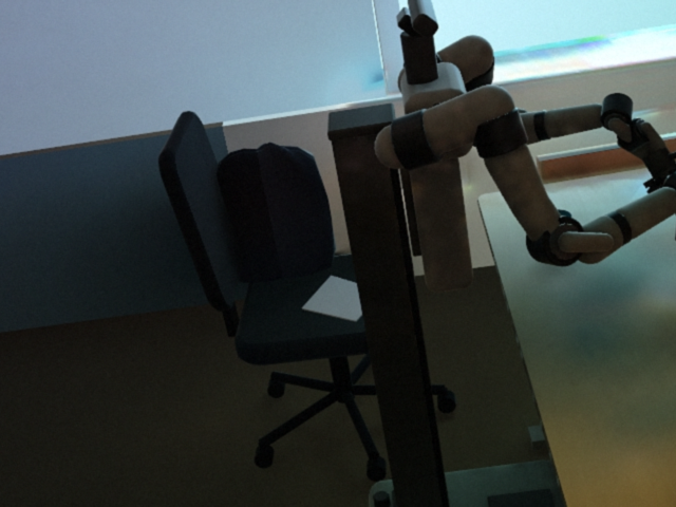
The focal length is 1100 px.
What distance is point <432, 452> from the camera at? Use feet.
Answer:
7.7
is point <556, 256> behind point <492, 226> depth-wise
Write 1 for yes and 0 for no.
Answer:
0
How far does the camera sit from point <385, 160>? Use feet.
Answer:
6.3
Which one is deeper in the image, point <587, 206> or point <411, 363>?
Answer:
point <587, 206>
depth of point <374, 136>
Use feet.
Answer:
6.6
What's the length of the vector from point <374, 136> to point <556, 256>? Use feet.
Answer:
1.3
How far is point <432, 452> located from point <492, 226>? Use feet.
Answer:
2.0
What's the distance between point <587, 206> and point <411, 363>? Use feet.
Answer:
2.4
